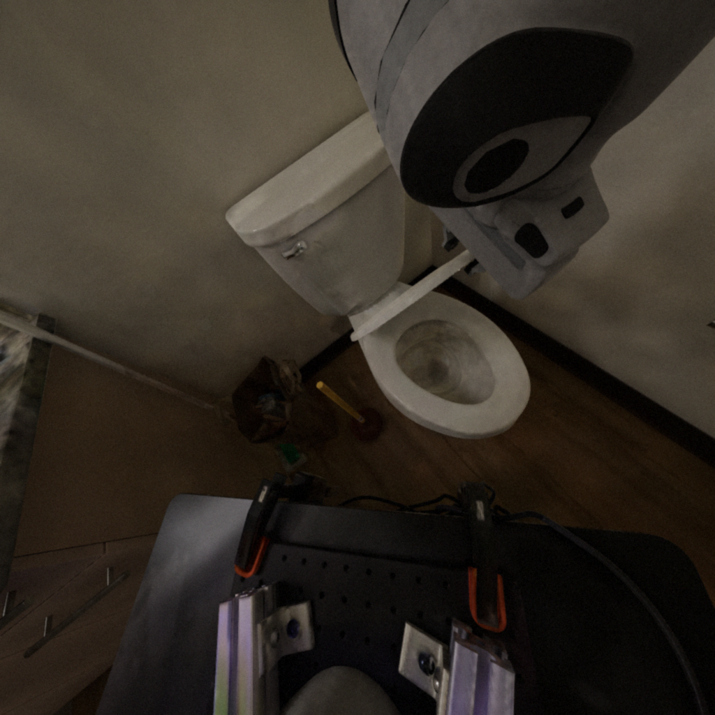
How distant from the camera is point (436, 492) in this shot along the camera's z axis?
90.4 cm

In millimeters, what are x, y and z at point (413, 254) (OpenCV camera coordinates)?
(259, -481, 1133)

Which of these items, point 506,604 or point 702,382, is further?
point 702,382

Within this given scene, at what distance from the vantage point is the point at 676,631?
0.191 m

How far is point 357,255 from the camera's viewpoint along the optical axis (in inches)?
26.66

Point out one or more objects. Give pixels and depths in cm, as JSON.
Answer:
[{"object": "long thin pole", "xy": [23, 325], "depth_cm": 48.3}, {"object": "cord", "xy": [667, 630], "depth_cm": 17.7}, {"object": "white toilet seat", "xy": [467, 319], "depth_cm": 70.2}, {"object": "toilet tank lid", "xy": [279, 200], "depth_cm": 54.5}, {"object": "plunger", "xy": [372, 421], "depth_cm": 104.8}, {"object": "white toilet lid", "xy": [443, 271], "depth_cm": 33.8}]

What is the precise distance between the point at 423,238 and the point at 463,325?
1.973 ft

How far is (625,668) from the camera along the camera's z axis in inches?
7.49

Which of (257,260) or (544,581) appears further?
(257,260)

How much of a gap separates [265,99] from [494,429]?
0.898 metres

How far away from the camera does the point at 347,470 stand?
3.386ft

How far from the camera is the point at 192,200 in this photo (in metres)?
0.578

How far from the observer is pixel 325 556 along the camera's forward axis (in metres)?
0.271

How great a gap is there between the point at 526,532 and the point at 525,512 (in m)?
0.024

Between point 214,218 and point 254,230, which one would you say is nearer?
point 254,230

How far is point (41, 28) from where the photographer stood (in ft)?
1.184

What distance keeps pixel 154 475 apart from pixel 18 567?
24.4 cm

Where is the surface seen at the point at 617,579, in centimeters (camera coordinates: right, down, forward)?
(22.7, 19.3, 21.2)
